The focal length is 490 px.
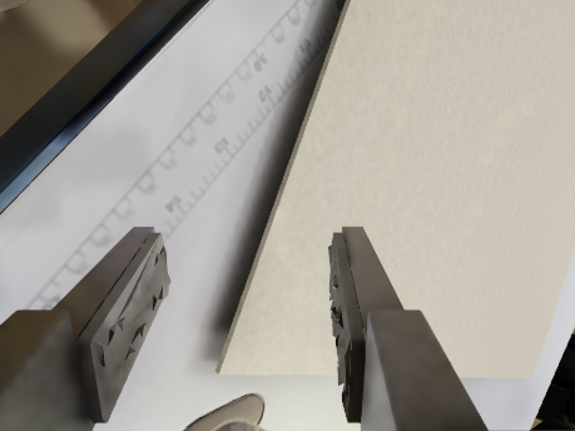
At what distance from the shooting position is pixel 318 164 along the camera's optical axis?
0.590ft

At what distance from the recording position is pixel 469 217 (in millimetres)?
278

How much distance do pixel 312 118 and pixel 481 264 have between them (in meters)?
0.185

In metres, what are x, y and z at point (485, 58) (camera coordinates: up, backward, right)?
(0.080, -0.247, 0.101)

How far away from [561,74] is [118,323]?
344 mm

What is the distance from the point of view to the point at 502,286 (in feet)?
1.108

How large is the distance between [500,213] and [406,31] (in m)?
0.160

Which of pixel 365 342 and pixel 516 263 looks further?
pixel 516 263

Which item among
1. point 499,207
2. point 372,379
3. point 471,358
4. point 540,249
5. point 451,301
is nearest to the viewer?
point 372,379

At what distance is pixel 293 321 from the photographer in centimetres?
18.7

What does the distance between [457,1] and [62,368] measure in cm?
21.9

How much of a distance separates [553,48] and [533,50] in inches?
1.24

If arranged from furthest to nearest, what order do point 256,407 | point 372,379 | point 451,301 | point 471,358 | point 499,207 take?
point 471,358
point 499,207
point 451,301
point 256,407
point 372,379

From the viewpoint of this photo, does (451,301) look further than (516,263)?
No

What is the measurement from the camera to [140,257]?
92mm

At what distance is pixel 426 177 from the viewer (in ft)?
0.769

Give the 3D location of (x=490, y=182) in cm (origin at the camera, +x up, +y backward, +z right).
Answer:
(2.0, -28.8, 12.1)

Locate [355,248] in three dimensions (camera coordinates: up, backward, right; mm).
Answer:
(-6, -93, 13)

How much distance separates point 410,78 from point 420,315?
16.4 centimetres

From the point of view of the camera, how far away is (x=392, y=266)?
232 millimetres

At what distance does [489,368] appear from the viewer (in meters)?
0.359

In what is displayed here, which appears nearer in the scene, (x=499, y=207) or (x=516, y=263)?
(x=499, y=207)

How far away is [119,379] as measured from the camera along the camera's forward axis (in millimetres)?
78
